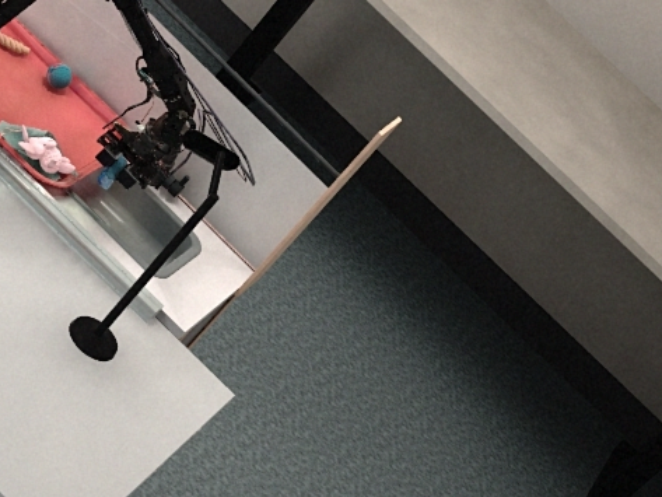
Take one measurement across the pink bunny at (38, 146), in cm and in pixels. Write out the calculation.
True size ≈ 9.7 cm
Opposite edges: (22, 131), (68, 173)
Size in the image = sqrt((68 - 22)^2 + (173 - 131)^2) = 62 px
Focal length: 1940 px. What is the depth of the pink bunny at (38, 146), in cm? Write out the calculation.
Distance from the camera = focal length * true size / size in the image = 1940 * 9.7 / 62 = 303.5 cm
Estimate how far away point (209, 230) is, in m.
3.161
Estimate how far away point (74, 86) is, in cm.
318.4
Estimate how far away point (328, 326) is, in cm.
467.0
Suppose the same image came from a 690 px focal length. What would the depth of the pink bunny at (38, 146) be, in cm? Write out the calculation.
Distance from the camera = focal length * true size / size in the image = 690 * 9.7 / 62 = 108.0 cm
